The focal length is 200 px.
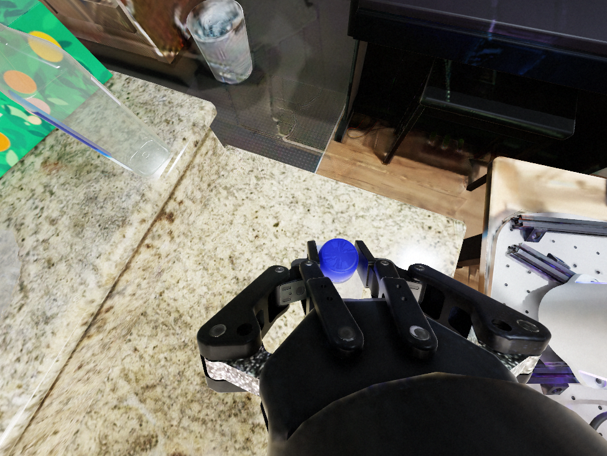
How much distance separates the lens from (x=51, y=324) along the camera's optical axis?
0.818ft

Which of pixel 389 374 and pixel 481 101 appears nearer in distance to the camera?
pixel 389 374

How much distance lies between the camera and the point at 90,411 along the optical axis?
1.062 feet

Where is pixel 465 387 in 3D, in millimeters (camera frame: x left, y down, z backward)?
(-28, 27, -34)

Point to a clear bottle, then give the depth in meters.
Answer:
(24, 63), 0.162 meters

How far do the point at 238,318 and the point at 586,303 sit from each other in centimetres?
53.7

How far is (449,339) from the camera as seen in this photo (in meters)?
0.075

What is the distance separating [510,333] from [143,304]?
18.33 inches

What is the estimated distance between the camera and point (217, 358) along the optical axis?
0.241 ft

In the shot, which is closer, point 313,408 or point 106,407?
point 313,408

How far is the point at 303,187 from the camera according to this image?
401 mm

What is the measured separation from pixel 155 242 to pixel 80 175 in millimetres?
140

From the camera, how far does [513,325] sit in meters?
0.078

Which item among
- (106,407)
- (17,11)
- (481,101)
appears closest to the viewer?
(17,11)

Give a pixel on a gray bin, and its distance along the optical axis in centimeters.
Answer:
(214, 28), 137.8 centimeters

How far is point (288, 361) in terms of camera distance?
6.7 cm

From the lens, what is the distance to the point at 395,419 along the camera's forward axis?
0.107 feet

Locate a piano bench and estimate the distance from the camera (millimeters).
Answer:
(555, 115), 801 millimeters

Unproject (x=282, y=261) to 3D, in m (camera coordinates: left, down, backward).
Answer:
(0.038, 0.059, -0.365)

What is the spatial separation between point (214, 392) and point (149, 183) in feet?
1.096
